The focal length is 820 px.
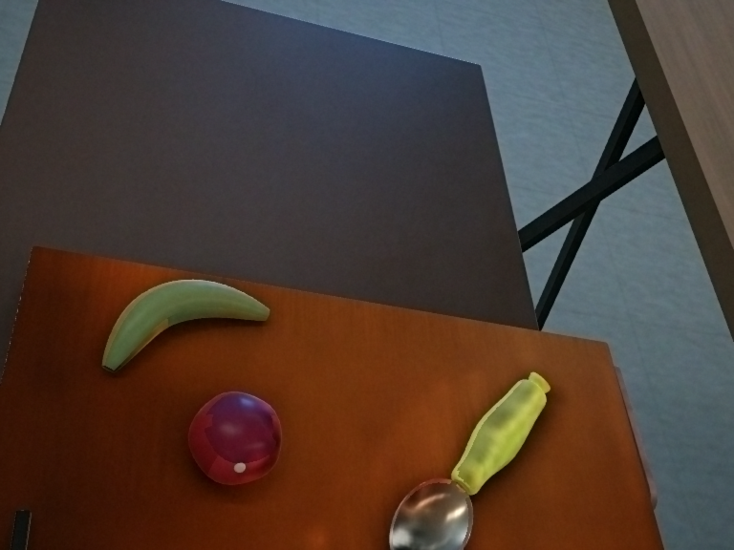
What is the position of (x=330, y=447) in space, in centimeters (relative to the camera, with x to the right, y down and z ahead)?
(-1.9, 8.8, 41.9)

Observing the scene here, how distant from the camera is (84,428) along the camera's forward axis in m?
0.383

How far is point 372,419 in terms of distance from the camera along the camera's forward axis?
0.437 meters

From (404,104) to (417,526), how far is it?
34.6 cm

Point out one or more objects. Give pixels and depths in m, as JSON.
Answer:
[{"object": "spoon", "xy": [448, 515], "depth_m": 0.414}, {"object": "pale green banana", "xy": [165, 302], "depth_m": 0.412}]

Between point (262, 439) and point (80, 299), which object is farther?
point (80, 299)

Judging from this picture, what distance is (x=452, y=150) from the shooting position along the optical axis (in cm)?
62.3

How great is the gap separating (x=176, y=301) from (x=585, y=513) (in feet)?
0.808

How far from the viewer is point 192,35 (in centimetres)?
60.3

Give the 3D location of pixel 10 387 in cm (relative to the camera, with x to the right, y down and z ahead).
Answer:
(-16.6, 5.2, 38.3)

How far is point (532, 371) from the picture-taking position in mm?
494

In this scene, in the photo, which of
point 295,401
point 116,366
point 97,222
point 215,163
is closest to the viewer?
point 116,366

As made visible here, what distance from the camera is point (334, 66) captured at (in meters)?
0.636

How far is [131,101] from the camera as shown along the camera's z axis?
543 mm

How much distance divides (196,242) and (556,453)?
0.243m

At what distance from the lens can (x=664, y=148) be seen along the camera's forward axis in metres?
0.404

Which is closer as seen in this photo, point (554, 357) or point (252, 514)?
point (252, 514)

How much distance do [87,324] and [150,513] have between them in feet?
0.340
